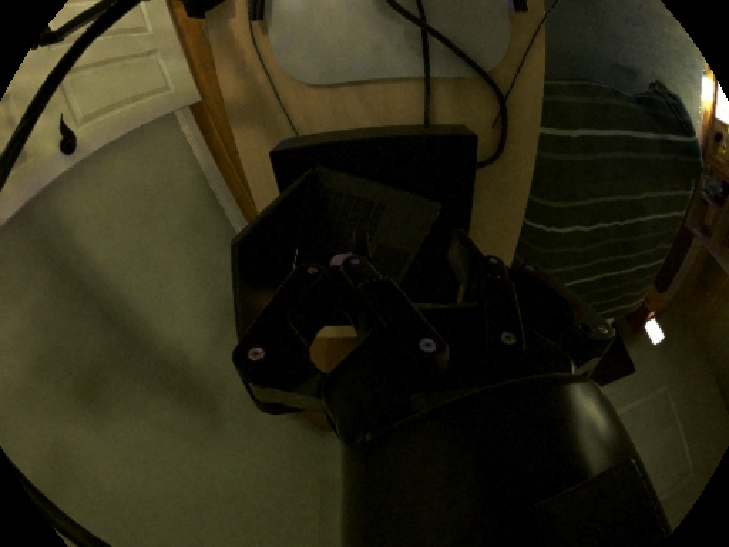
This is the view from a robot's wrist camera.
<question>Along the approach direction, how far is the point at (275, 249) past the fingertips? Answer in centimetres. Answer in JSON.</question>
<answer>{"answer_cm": 21.3}</answer>
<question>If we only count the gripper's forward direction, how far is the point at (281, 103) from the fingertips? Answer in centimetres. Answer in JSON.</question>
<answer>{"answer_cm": 39.0}</answer>
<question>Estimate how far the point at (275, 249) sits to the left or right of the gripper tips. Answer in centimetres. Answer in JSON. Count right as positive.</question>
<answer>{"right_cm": -15.3}</answer>
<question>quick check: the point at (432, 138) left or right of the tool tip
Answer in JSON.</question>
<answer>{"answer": "right"}</answer>
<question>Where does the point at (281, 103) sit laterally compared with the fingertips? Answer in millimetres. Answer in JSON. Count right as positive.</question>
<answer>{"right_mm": -169}</answer>
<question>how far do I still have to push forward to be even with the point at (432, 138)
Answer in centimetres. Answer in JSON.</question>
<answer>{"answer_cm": 29.7}</answer>
